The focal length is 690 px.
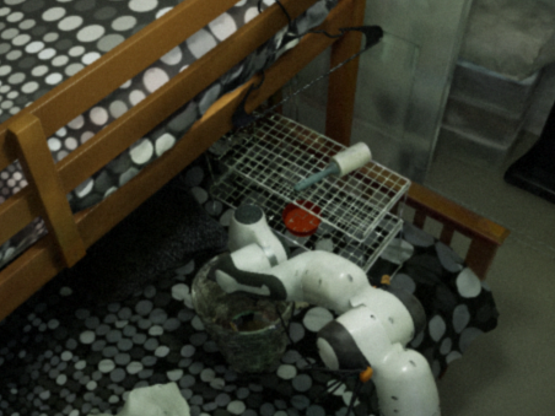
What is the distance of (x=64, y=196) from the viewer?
49.64 inches

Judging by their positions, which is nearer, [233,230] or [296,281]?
[296,281]

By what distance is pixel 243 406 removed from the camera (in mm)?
1859

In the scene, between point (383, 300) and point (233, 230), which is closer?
point (383, 300)

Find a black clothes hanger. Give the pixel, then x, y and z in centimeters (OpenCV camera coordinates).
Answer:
(371,38), at (21.8, -39.5, 165.5)

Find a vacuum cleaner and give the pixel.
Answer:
(510, 179)

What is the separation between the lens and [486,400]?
8.928ft

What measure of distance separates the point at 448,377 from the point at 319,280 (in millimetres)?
1672

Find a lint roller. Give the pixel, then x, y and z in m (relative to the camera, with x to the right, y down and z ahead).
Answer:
(339,161), at (0.167, -0.126, 1.899)

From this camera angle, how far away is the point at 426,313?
2.11 meters

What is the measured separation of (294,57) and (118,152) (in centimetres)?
59.0

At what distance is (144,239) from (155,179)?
0.61 meters

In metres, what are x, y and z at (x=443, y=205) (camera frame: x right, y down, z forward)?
(0.507, -0.006, 2.155)

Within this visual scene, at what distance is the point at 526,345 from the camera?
288.2cm

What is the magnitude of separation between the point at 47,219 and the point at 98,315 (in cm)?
86.0

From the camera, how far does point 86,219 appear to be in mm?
1382

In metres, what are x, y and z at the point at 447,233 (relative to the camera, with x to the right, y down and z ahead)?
(0.536, 0.083, 2.222)

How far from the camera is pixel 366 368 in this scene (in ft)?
4.04

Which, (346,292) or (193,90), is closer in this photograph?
(346,292)

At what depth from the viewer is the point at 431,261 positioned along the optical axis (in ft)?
7.14
